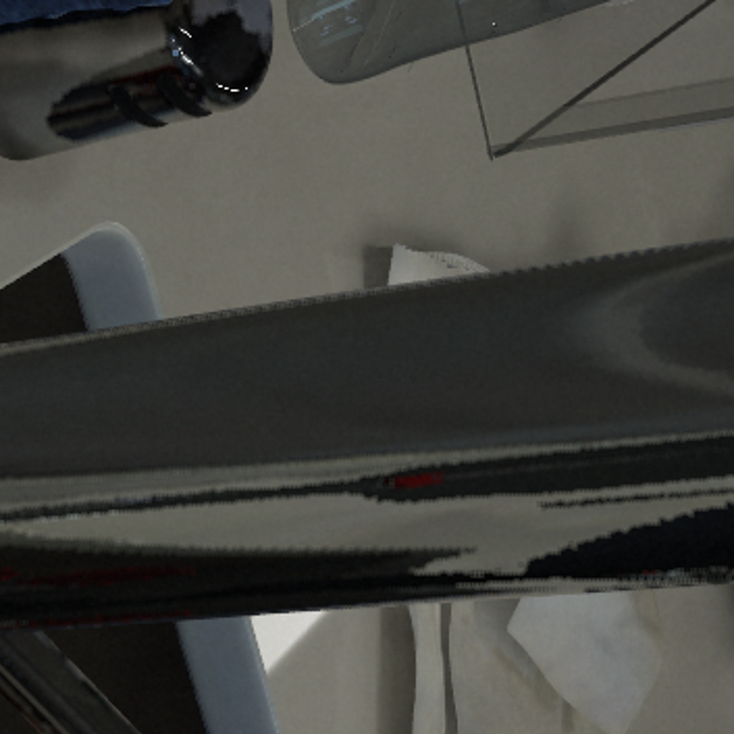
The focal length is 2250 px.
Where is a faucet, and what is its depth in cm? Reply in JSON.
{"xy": [574, 448], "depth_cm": 14.1}
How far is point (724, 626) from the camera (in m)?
0.805
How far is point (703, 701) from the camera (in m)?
0.783
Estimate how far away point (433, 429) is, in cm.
14.6
